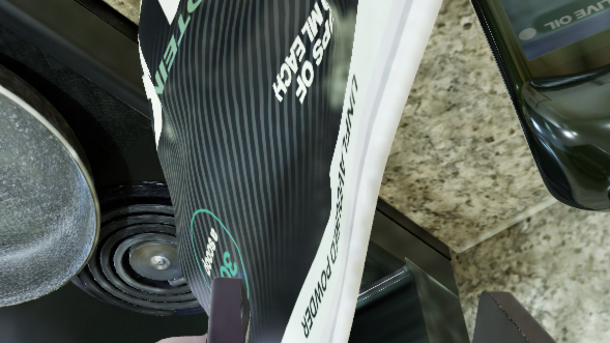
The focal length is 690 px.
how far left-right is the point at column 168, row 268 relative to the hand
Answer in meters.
Left 0.09 m

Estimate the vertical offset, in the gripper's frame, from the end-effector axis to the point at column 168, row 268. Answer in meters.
Down 0.16 m

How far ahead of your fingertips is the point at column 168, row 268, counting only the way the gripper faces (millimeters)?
408 mm

